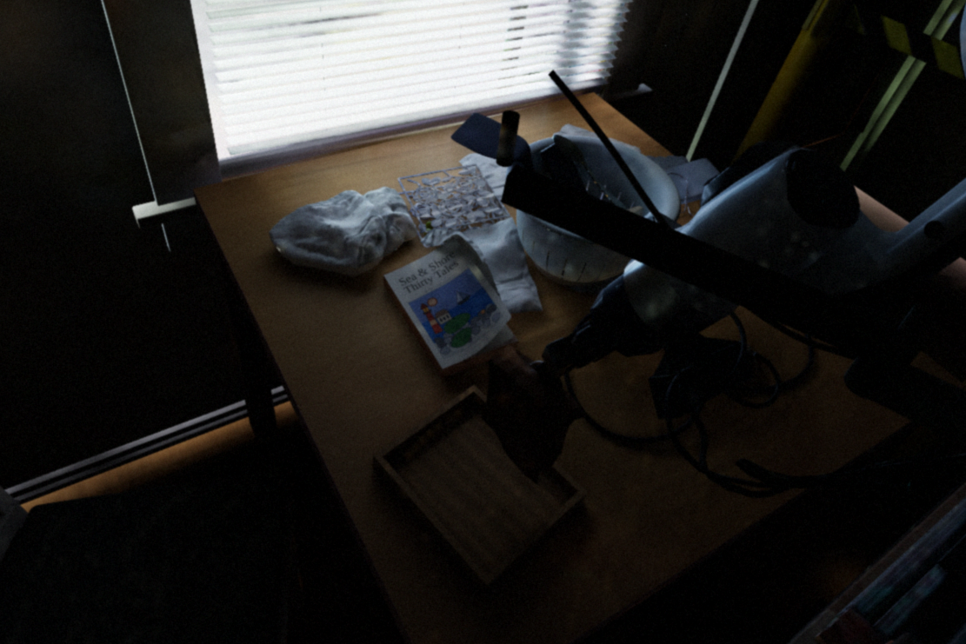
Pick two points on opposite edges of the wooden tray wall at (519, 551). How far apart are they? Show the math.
Actual size: about 16.9 cm
Opposite edges: (479, 589), (583, 491)
Apparent size = sqrt((583 - 479)^2 + (589 - 491)^2) = 143 px
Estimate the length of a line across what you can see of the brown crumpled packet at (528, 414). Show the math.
Actual size: about 11.2 cm
Opposite edges: (489, 380), (563, 444)
Apparent size = sqrt((563 - 489)^2 + (444 - 380)^2) = 98 px
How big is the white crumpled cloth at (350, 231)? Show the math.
Actual size: about 21.4 cm
Opposite edges: (286, 258), (407, 209)
Apparent size = sqrt((407 - 286)^2 + (258 - 209)^2) = 131 px
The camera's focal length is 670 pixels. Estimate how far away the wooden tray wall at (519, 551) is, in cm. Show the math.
Depth = focal length * actual size / apparent size = 670 * 16.9 / 143 = 79.2 cm
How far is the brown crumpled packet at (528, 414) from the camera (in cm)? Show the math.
Depth = focal length * actual size / apparent size = 670 * 11.2 / 98 = 76.6 cm
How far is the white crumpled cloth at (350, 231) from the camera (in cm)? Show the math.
Depth = focal length * actual size / apparent size = 670 * 21.4 / 131 = 109.5 cm
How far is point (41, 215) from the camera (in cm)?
110.5
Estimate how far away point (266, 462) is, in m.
1.63
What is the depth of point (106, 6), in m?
0.93
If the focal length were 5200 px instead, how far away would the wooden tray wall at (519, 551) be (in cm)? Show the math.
Depth = focal length * actual size / apparent size = 5200 * 16.9 / 143 = 614.5 cm
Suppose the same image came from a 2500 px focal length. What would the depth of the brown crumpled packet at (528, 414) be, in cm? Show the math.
Depth = focal length * actual size / apparent size = 2500 * 11.2 / 98 = 285.7 cm
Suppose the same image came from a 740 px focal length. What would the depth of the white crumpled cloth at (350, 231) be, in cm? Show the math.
Depth = focal length * actual size / apparent size = 740 * 21.4 / 131 = 120.9 cm
